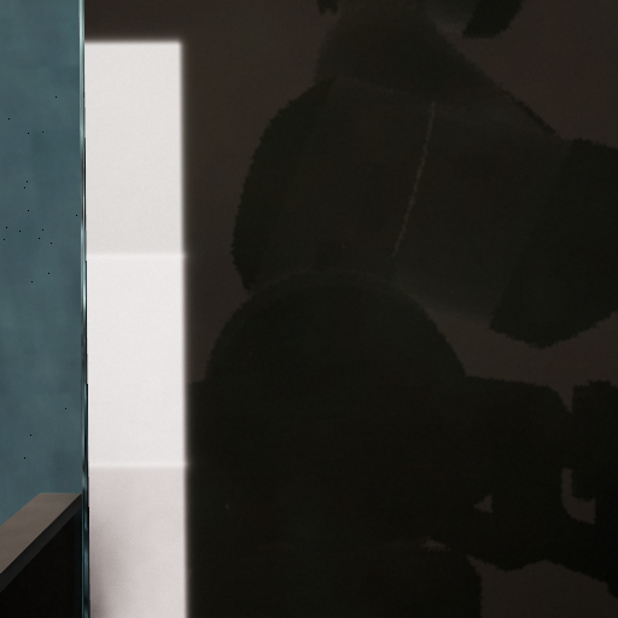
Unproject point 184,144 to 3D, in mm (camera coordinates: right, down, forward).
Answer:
(-14, -18, 76)

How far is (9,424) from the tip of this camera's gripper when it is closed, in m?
0.14

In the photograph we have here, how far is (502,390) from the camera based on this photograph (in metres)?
0.08

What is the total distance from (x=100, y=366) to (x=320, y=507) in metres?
0.03

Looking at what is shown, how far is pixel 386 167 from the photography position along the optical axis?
0.08 metres

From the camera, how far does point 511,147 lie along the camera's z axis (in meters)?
0.08

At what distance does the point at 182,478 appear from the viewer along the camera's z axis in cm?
7.7

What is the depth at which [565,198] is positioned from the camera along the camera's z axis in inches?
3.01

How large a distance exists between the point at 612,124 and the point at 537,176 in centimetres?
1.0

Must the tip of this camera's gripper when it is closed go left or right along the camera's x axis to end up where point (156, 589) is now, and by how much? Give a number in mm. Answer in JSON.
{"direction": "left", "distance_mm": 28}

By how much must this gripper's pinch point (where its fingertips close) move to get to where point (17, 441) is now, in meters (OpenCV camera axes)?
(-0.093, 0.005, 0.106)

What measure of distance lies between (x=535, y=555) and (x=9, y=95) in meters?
0.18

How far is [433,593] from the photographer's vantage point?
7.8 centimetres

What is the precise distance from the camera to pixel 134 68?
2.97 inches

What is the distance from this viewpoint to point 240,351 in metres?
0.08

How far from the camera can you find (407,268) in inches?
3.01

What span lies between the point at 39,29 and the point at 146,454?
0.15 m

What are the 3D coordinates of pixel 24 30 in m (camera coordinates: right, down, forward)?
(-0.077, -0.076, 0.187)

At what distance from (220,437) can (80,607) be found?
0.081 ft

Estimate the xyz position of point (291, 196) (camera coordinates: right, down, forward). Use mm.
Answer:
(-2, -12, 76)

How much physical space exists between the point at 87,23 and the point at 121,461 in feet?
0.16
